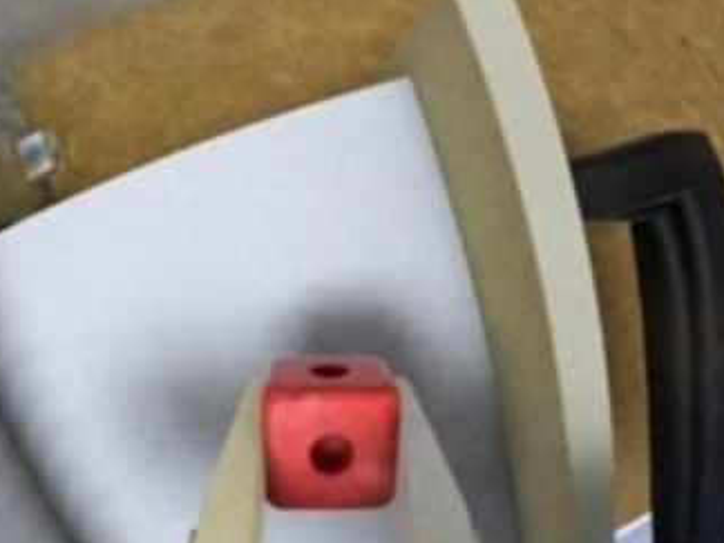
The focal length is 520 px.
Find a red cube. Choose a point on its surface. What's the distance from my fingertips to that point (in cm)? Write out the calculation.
Where the fingertips would meet: at (328, 394), depth ~ 14.8 cm
Red cube: at (307, 439), depth ~ 12.5 cm
Forward = object depth - fingertip depth = 12.5 - 14.8 = -2.3 cm
Right of the fingertips ~ -0.6 cm
Down from the fingertips ~ 0.8 cm
Distance = sqrt(forward**2 + right**2 + down**2) = sqrt((-2.3)**2 + (-0.6)**2 + 0.8**2) = 2.5 cm
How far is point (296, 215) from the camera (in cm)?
18.8
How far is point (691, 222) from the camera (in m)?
0.139
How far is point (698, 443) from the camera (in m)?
0.160
